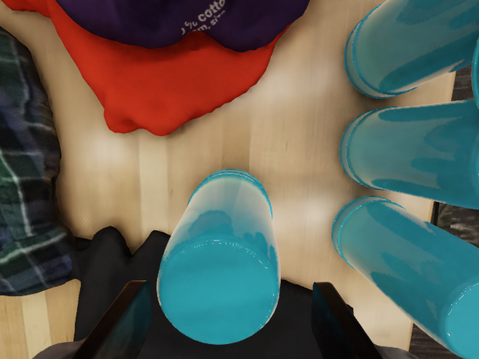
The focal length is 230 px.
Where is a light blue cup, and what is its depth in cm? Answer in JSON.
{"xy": [231, 252], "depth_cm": 9.4}
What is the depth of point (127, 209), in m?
0.230
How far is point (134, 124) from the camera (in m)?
0.209
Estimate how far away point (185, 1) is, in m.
0.141
